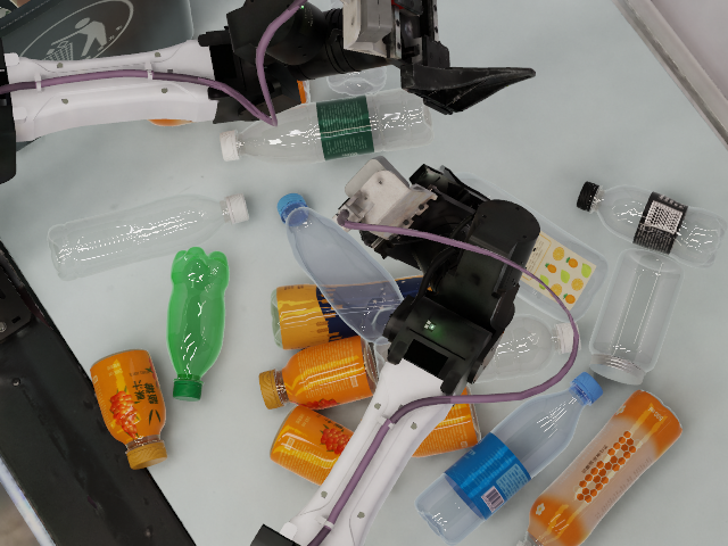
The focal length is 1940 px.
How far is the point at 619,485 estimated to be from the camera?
6.405ft

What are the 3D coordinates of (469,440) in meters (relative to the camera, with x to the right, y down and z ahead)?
(0.107, 0.171, 1.981)

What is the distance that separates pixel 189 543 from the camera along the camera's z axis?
2.016m

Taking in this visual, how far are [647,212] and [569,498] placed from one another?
31.4cm

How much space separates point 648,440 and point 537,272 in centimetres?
22.1

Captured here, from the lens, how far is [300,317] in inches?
79.00

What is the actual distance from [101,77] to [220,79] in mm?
104

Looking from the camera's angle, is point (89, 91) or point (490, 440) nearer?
point (89, 91)

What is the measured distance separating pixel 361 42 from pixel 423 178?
0.163 m

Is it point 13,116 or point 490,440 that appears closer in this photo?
point 13,116

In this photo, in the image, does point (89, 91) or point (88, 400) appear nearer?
point (89, 91)

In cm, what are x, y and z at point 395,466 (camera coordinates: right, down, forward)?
(2.5, 15.8, 158.1)

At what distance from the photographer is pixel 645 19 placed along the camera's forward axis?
2.157 meters

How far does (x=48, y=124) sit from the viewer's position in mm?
1697

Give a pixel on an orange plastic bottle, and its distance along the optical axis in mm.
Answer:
[129, 369], 2003 mm

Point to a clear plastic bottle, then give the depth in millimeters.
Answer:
(639, 215), 2026 millimeters

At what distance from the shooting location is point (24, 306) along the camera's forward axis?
207.4 cm

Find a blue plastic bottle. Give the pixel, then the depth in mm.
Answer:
(555, 428), 1967 mm

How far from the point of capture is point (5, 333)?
2.068m

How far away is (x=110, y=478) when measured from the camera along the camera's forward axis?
203.9cm

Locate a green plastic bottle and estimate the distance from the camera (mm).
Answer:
[200,327], 2015 mm
